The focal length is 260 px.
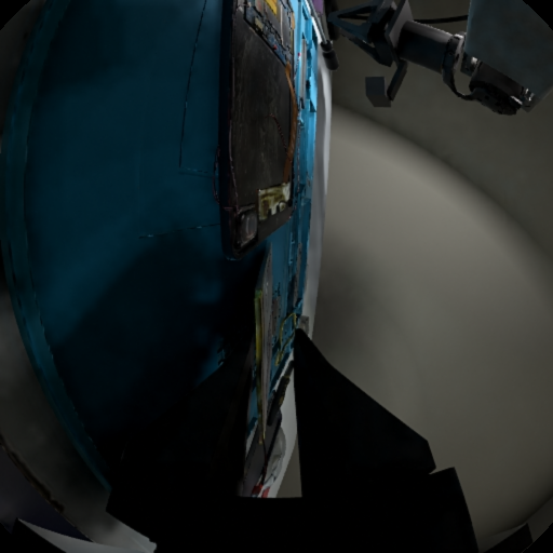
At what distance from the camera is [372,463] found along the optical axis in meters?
0.035

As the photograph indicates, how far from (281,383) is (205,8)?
29.7 centimetres

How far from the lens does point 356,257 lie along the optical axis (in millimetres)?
601

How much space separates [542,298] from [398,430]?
851mm

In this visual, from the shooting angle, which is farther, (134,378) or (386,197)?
(386,197)

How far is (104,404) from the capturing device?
2.18 inches

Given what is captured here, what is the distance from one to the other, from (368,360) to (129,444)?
69.8 cm

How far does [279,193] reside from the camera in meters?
0.171

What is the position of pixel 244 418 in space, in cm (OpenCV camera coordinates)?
(-1.2, 5.5, 8.8)

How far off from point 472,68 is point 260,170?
27.0 cm

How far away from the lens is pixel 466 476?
61.3cm

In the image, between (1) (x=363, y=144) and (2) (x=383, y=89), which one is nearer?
(2) (x=383, y=89)

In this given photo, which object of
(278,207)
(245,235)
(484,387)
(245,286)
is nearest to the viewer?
(245,235)

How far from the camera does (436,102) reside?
1.474 ft

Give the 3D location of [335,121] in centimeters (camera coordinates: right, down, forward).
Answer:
(14.6, -38.5, 54.2)

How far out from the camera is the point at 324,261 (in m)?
0.627

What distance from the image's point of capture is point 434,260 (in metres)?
0.544
